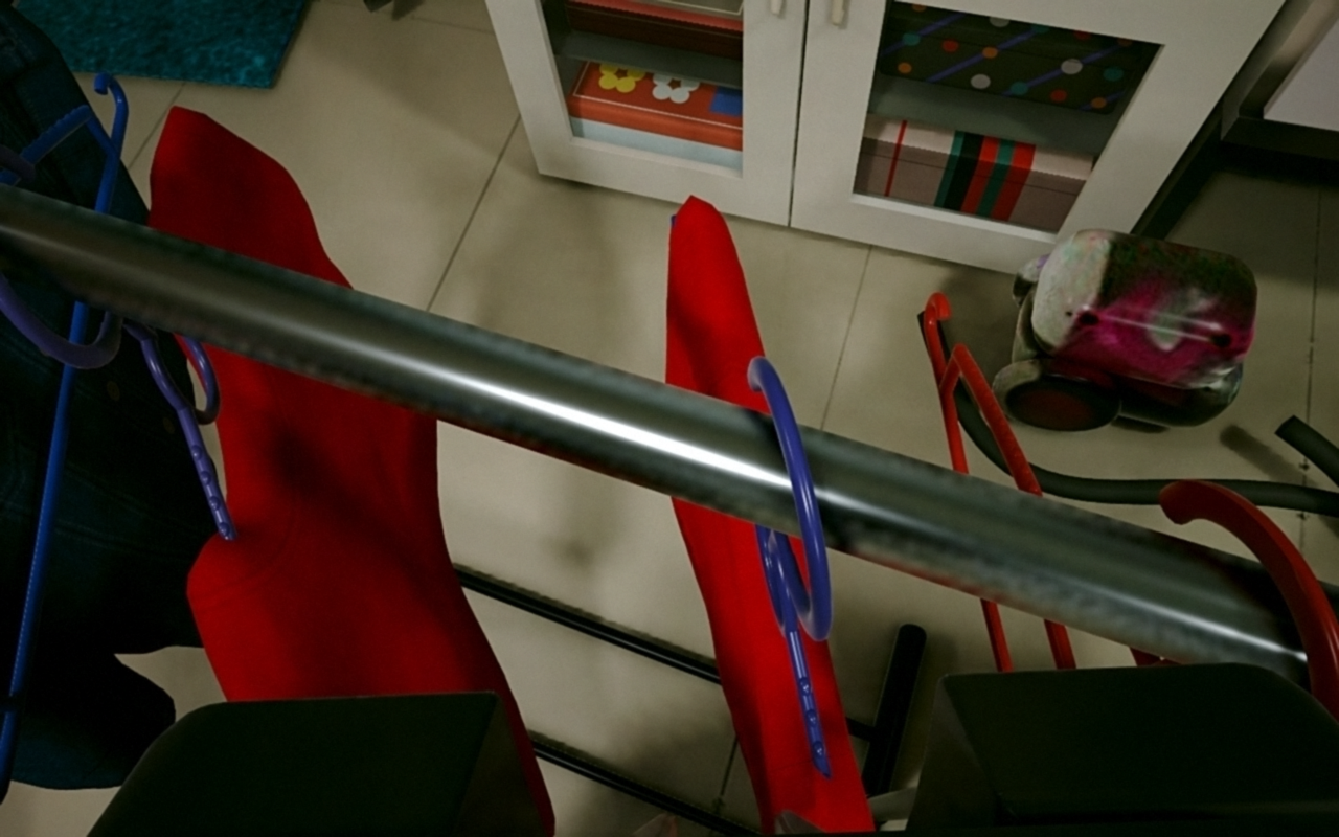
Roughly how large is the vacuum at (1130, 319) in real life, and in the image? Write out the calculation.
True span ≈ 22.3 cm
Endpoints: (1110, 422), (1148, 237)
Span in pixels = √((1148 − 1110)² + (422 − 237)²) = 189 px
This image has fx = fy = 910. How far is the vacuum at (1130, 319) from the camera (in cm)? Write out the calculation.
Depth = focal length × true span ÷ span in pixels = 910 × 22.3 ÷ 189 = 107.4 cm
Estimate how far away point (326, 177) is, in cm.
144.4
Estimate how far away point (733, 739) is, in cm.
106.5
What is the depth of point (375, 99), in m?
1.502
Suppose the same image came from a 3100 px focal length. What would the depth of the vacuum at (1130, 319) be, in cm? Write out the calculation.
Depth = focal length × true span ÷ span in pixels = 3100 × 22.3 ÷ 189 = 365.8 cm
